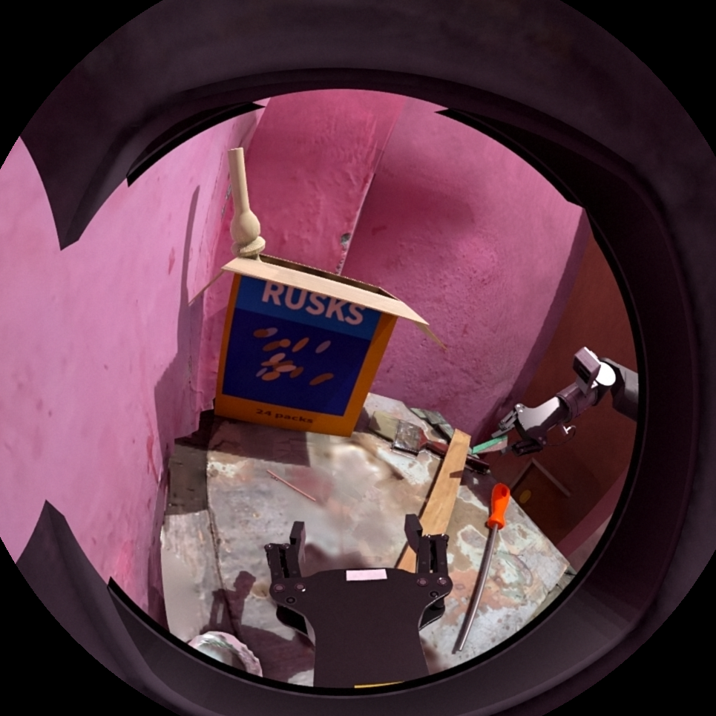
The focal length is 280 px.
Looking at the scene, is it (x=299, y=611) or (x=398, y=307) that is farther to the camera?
(x=398, y=307)

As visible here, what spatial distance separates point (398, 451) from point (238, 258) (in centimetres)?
37.0

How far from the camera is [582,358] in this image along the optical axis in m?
0.308

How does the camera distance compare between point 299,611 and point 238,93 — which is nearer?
point 238,93

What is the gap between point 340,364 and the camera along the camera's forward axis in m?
0.381

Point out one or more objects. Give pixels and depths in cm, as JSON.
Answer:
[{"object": "long wooden batten", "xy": [435, 516], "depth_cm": 31.2}, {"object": "red handled paint brush", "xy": [398, 430], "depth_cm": 48.3}, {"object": "cardboard box", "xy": [282, 353], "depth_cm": 35.6}, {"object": "cream turned wooden spindle", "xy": [245, 248], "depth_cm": 28.1}]

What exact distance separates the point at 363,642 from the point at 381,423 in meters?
0.425

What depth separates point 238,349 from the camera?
340 millimetres

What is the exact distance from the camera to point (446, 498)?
34.7cm

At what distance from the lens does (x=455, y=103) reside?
11mm

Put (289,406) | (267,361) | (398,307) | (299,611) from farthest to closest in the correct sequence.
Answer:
(289,406) > (267,361) > (398,307) > (299,611)

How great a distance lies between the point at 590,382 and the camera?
1.018ft

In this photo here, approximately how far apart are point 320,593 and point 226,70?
15.7cm

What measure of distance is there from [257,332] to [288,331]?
0.132ft

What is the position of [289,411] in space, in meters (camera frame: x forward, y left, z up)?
(0.397, 0.100, -0.078)

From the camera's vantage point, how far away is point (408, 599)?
0.310 feet

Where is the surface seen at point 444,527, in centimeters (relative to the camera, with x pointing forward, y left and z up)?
(29.6, -10.9, -21.5)

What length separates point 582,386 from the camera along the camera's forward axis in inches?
14.32
